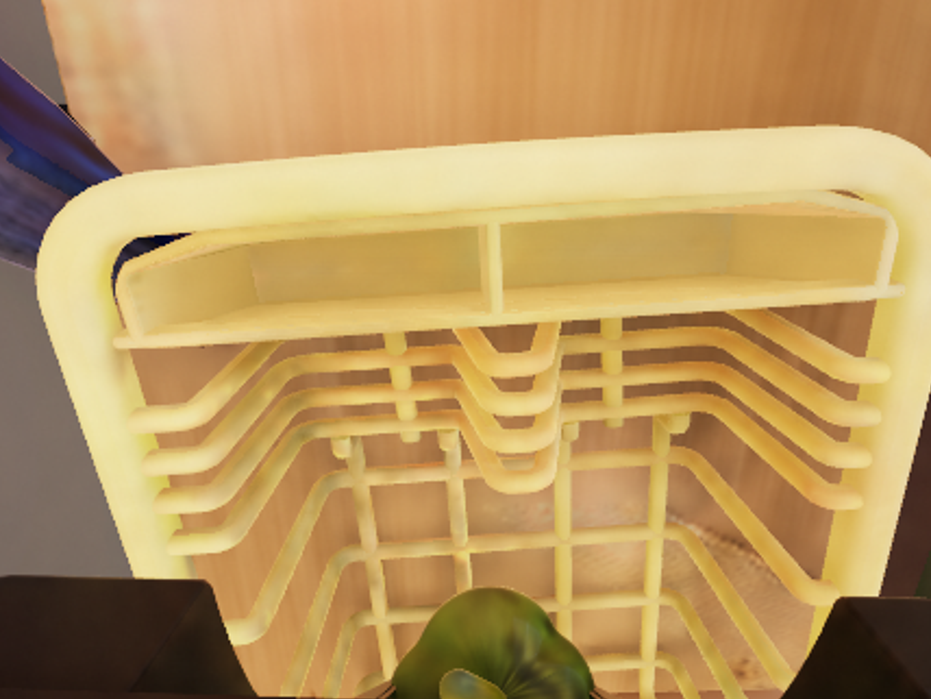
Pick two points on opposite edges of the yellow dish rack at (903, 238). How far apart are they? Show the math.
Actual span ≈ 12.9 cm
Edges: (93, 459), (921, 421)
Span in the image = √((921 - 93)² + (459 - 421)²) = 829 px
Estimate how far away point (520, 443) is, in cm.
10.9
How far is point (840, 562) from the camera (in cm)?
10.9
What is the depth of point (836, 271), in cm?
9.5
